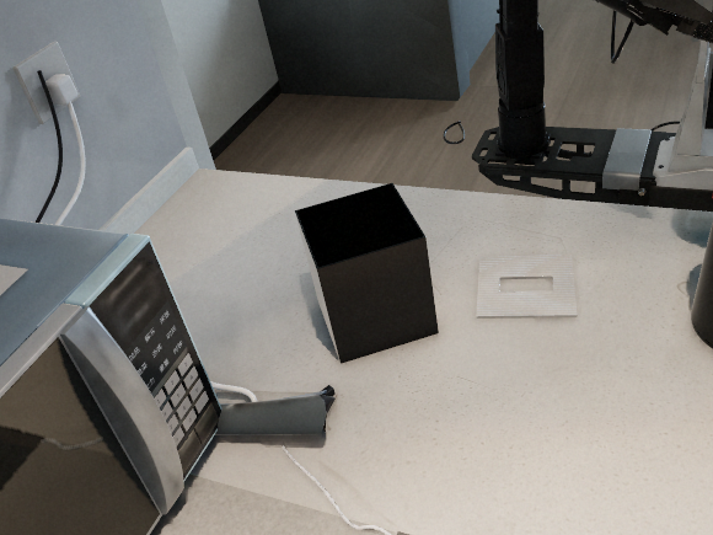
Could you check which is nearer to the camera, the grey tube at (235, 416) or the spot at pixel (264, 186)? grey tube at (235, 416)
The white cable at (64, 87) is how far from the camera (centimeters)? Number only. 104.5
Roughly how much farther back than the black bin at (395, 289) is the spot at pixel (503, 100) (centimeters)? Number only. 41.2
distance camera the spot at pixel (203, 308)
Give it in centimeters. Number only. 106.3
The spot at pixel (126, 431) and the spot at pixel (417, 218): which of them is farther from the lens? spot at pixel (417, 218)
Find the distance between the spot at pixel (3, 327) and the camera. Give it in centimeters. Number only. 62.4
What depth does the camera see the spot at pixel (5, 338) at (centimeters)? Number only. 61.1
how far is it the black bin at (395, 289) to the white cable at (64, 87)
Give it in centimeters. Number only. 55.1
